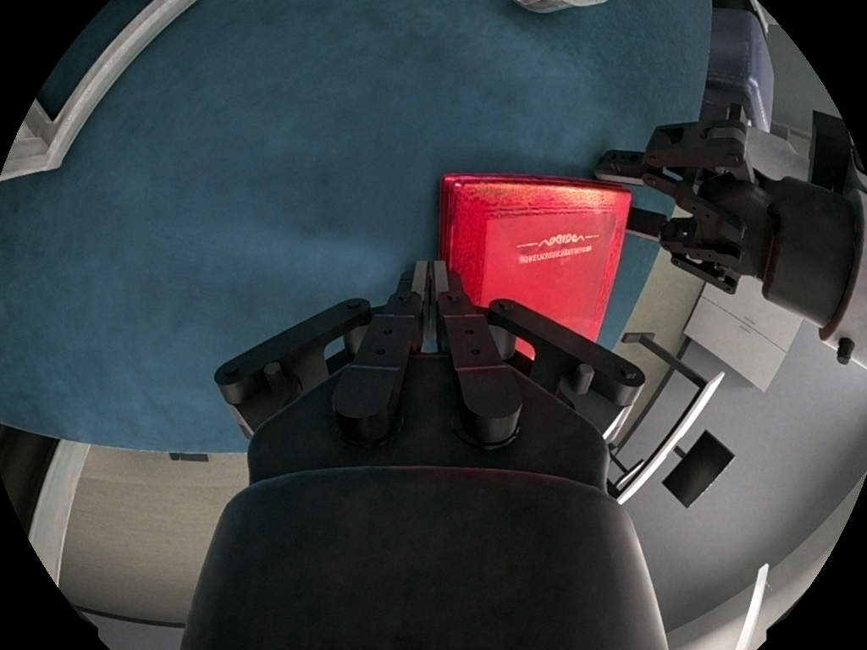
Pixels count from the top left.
Input: To grab the spot at pixel (676, 108), do I steer left or right?
Output: right
Input: Checking alignment with the spot at pixel (534, 30): does the arm go left or right?
Output: right
Input: Is the spot at pixel (559, 41) positioned to the left or right of the gripper in this frame?
Output: right
Input: I'd like the distance from the camera to the spot at pixel (534, 30).
Output: 11.3 centimetres
